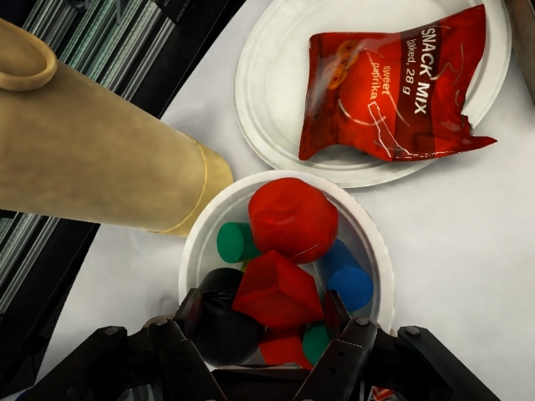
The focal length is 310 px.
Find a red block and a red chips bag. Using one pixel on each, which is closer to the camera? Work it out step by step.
Red block: at (267, 285), depth ≈ 17.6 cm
Red chips bag: at (391, 97), depth ≈ 21.0 cm
Compare the depths: 17.6 < 21.0
Closer: red block
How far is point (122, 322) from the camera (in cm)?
33.2
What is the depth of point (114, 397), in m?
0.119
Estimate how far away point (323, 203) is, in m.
0.201
